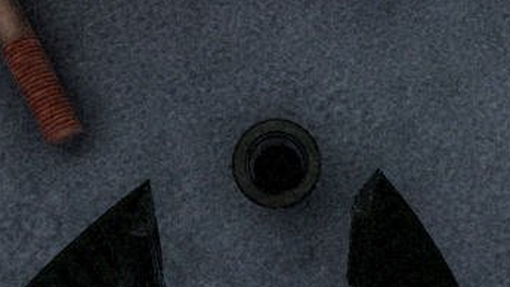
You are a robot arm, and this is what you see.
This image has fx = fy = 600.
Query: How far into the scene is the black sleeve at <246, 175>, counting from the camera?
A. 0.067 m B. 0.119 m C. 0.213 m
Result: B. 0.119 m
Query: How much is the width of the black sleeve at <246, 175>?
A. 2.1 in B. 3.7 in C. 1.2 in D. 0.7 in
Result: D. 0.7 in
